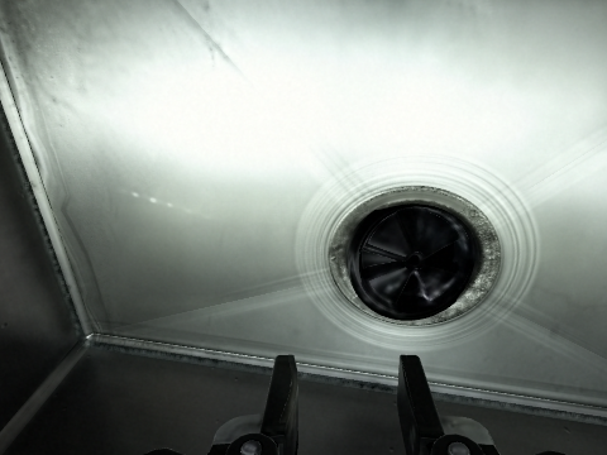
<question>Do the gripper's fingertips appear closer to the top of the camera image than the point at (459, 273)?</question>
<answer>No.</answer>
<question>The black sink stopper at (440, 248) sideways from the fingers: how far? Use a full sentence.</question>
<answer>I need to move sideways to line up with the black sink stopper at (440, 248), and the move is 68 millimetres to the right.</answer>
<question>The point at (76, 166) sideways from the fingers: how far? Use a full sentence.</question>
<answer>I need to move sideways to line up with the point at (76, 166), and the move is 171 millimetres to the left.</answer>
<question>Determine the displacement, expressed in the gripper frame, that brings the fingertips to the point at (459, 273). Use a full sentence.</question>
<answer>In the end effector's own frame, reaching the point at (459, 273) takes a move of 84 millimetres to the right, 22 millimetres down and 146 millimetres forward.</answer>
